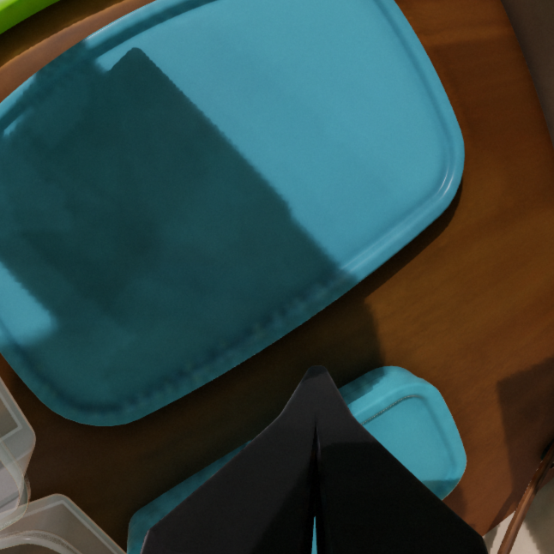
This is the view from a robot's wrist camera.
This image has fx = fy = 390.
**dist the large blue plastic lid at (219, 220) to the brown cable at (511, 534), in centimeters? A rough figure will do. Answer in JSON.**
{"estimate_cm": 20}

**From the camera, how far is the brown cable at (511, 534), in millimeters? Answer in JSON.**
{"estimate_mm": 141}

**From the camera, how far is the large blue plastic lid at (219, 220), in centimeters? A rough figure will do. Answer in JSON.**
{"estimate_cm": 12}

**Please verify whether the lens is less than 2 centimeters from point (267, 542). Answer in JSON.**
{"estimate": false}

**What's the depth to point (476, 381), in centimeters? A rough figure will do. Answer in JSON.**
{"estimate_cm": 16}

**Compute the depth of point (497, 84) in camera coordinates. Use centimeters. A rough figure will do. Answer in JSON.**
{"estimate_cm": 14}

